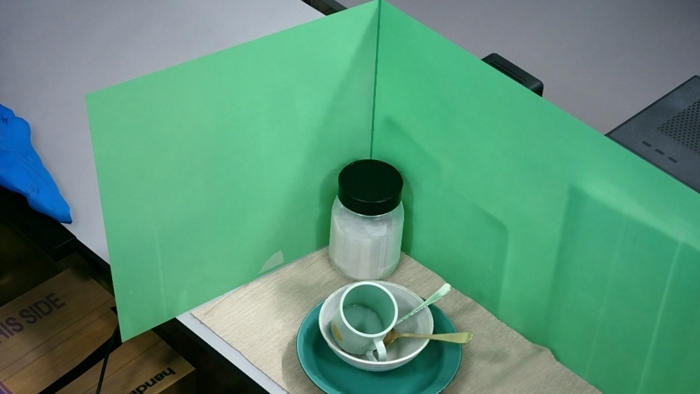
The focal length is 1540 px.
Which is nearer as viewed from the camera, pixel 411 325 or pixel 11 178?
pixel 411 325

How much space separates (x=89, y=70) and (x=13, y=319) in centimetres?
50.3

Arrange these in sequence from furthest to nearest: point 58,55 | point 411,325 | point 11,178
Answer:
point 58,55 > point 11,178 > point 411,325

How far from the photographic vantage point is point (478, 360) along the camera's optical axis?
2.33 metres

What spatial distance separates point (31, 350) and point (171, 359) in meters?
0.23

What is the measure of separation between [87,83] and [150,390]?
62.1 centimetres

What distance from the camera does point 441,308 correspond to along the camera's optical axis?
7.910ft

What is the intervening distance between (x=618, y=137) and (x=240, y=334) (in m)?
0.66

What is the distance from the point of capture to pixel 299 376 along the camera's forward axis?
2.29 m

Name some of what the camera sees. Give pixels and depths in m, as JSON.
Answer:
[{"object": "jar", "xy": [379, 254], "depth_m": 2.404}, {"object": "gold utensil", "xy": [464, 338], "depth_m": 2.216}, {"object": "light green mug", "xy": [359, 308], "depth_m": 2.321}]

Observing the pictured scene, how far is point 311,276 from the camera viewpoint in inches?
96.44

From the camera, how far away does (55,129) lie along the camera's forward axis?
2689 millimetres

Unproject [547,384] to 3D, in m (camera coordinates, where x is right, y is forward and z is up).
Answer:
(0.295, 2.304, -0.280)

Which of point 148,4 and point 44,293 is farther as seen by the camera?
point 148,4

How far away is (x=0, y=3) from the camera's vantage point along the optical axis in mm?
2960

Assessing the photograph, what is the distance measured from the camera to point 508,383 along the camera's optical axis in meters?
2.30

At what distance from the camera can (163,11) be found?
9.739 ft

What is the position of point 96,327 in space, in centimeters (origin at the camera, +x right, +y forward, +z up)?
(-42.6, 258.2, -22.0)
